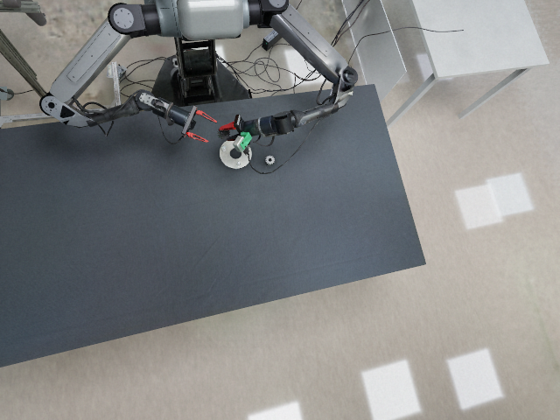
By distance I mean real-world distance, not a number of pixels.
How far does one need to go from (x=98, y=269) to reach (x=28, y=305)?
0.856ft

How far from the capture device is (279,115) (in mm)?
1266

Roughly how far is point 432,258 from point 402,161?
0.73m

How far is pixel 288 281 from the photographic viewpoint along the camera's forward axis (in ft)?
5.07

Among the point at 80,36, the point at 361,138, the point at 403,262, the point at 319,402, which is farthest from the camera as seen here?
the point at 80,36

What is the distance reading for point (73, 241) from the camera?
144.5 cm

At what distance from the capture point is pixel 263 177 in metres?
1.63

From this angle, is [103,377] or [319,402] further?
[319,402]

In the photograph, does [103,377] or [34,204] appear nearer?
[34,204]

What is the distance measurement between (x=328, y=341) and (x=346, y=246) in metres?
1.03

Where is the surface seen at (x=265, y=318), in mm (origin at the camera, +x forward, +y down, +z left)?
(2365, 674, 90)

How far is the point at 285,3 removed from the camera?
1.27 meters

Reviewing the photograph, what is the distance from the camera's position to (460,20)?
2194mm

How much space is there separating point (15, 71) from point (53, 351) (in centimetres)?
201.3

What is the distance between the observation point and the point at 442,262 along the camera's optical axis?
8.695 ft

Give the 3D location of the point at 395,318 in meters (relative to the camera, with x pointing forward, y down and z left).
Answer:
(2.503, 0.713, -0.765)

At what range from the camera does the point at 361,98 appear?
1.80 m

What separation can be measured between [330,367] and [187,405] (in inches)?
34.47

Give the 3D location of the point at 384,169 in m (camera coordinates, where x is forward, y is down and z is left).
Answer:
(1.736, -0.186, -0.479)

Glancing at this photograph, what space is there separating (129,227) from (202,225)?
0.28 metres

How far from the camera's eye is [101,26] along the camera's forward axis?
1.17 m

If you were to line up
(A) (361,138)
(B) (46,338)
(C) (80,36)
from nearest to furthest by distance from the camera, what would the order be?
(B) (46,338) < (A) (361,138) < (C) (80,36)

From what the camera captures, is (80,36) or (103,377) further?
(80,36)
